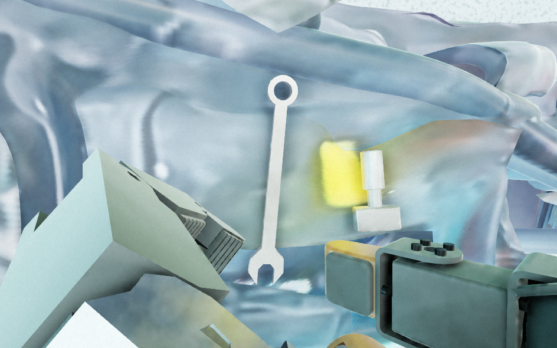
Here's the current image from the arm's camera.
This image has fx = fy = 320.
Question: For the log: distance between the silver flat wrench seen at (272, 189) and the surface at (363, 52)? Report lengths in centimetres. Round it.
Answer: 8 centimetres

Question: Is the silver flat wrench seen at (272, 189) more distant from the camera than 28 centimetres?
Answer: no

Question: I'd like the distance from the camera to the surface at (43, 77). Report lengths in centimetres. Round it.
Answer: 13 centimetres

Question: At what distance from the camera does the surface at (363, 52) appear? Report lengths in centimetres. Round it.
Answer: 16 centimetres

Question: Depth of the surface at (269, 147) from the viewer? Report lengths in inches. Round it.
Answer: 7 inches

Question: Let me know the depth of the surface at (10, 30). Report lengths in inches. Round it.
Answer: 5 inches

